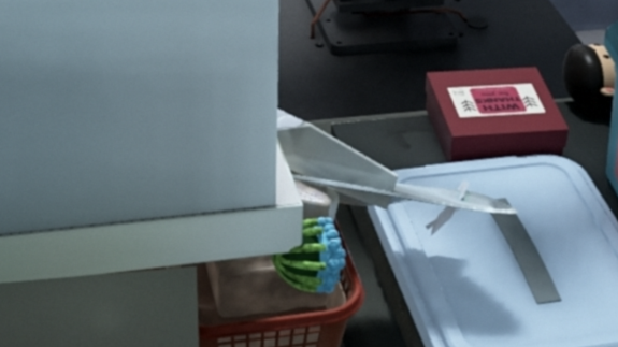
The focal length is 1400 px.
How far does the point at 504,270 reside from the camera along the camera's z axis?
1.089 meters

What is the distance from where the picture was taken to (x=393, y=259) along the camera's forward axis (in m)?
1.112

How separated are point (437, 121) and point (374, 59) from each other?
1.734ft

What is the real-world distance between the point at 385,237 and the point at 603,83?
0.294 m

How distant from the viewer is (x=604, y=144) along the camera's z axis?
127.3 centimetres

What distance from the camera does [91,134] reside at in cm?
79.3

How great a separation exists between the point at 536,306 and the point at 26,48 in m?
0.467

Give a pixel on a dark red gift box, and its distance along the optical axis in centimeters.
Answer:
(497, 129), 121.6 centimeters

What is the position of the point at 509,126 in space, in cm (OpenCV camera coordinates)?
(17.6, -4.2, 122.1)

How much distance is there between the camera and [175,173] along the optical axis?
0.819 metres

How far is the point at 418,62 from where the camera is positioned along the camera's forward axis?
177.3 cm

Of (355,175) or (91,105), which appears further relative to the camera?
(355,175)

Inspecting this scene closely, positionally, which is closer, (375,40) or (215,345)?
(215,345)

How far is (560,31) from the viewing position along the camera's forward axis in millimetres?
1855

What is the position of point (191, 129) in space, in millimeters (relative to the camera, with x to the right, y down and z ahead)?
(-66, -25, 805)

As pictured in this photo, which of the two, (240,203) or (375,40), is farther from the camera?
(375,40)

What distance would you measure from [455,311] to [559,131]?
0.813ft

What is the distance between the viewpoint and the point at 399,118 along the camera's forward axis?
129.9 centimetres
